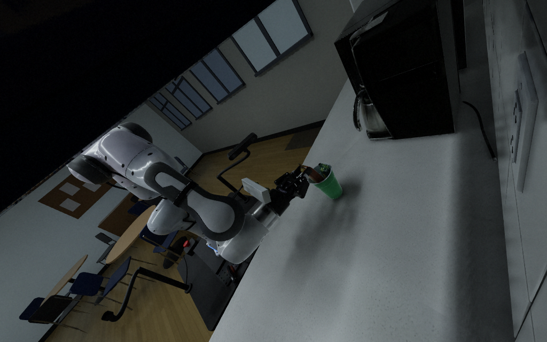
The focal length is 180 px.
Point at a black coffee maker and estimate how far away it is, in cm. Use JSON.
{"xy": [417, 84], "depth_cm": 49.1}
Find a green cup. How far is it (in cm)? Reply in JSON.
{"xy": [329, 187], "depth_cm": 60.3}
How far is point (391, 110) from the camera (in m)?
0.582
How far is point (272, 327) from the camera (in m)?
0.497
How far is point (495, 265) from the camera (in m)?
0.331
